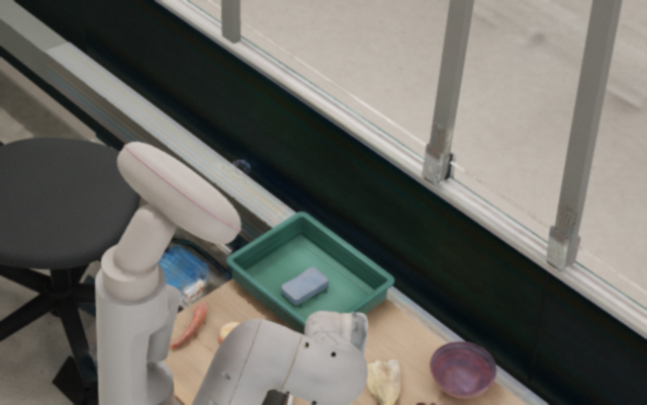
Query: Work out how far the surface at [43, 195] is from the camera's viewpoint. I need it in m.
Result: 3.28
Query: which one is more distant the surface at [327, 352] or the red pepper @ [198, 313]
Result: red pepper @ [198, 313]
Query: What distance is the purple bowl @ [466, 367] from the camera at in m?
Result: 2.99
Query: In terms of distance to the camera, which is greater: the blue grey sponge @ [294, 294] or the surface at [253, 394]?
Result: blue grey sponge @ [294, 294]
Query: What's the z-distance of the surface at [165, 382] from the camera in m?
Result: 2.27
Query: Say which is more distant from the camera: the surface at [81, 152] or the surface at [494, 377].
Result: surface at [81, 152]
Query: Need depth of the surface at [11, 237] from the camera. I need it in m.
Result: 3.16
